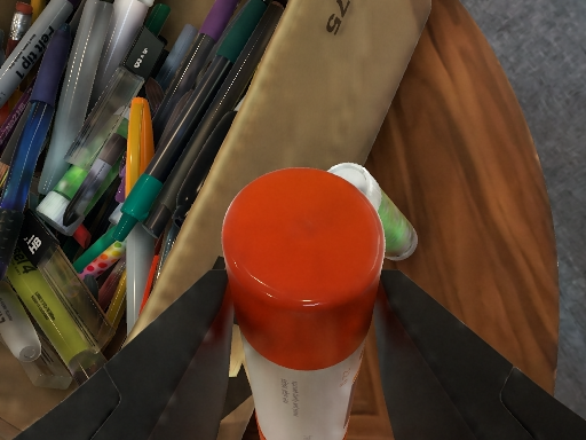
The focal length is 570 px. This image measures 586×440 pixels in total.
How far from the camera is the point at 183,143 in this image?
0.237m

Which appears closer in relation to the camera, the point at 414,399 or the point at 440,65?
the point at 414,399

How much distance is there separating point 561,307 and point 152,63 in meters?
0.537

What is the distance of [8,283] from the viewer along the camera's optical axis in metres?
0.276

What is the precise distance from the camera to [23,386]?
23.0cm

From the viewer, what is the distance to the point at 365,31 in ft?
0.701

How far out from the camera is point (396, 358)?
3.49 inches

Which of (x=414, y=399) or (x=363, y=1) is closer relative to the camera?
(x=414, y=399)

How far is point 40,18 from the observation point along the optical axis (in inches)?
11.65

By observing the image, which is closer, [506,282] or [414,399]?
[414,399]

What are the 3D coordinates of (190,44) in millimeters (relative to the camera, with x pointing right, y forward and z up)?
(-56, 312, 96)

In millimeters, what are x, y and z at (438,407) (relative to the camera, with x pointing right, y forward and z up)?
(18, 71, -23)

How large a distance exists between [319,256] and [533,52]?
753 mm

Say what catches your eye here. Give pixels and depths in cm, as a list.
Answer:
- lead case (84,309): 24.0 cm
- green tube (397,246): 22.7 cm
- blue pen (33,130): 27.0 cm

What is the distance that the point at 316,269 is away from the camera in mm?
84

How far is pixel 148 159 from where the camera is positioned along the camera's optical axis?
0.790 ft

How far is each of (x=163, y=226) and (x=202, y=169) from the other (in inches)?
1.36

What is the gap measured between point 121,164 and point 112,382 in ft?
0.657
